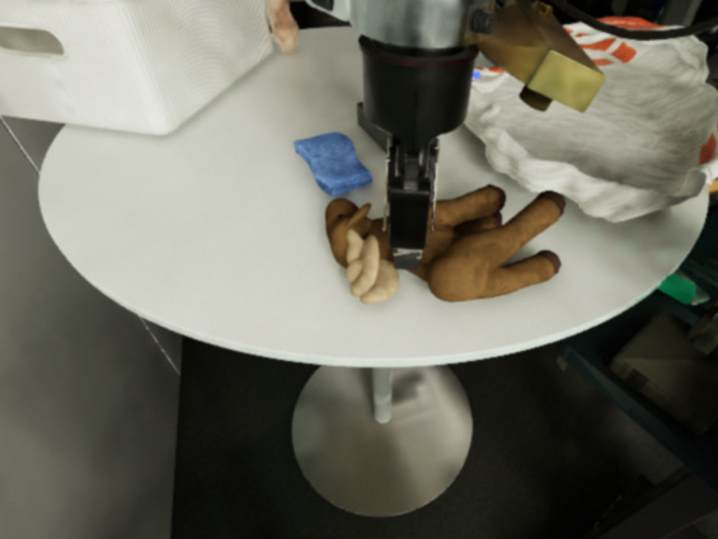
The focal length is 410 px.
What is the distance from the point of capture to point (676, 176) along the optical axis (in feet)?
1.57

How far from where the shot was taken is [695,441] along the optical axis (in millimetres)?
298

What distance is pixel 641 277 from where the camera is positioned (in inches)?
14.42

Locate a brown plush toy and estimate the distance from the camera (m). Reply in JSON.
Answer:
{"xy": [473, 251], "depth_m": 0.320}

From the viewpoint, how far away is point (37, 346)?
2.802 feet

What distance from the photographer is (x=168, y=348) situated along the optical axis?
1.53 metres

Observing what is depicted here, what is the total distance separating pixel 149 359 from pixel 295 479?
0.58 m

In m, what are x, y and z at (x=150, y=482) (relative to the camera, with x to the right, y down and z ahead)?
(-0.548, 0.571, 1.176)

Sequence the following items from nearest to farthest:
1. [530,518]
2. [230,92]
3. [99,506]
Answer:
1. [230,92]
2. [99,506]
3. [530,518]

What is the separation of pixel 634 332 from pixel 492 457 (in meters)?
1.08

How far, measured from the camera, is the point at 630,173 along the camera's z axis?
49.1 cm

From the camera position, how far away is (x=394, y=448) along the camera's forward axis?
4.351ft

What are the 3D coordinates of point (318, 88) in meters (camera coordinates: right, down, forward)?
(-0.064, -0.305, 0.707)

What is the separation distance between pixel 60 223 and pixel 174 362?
120.9 cm

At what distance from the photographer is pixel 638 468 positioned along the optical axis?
1217 millimetres

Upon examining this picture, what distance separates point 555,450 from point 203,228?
1.32m

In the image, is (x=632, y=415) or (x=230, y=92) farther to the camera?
(x=230, y=92)

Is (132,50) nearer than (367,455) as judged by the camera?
Yes
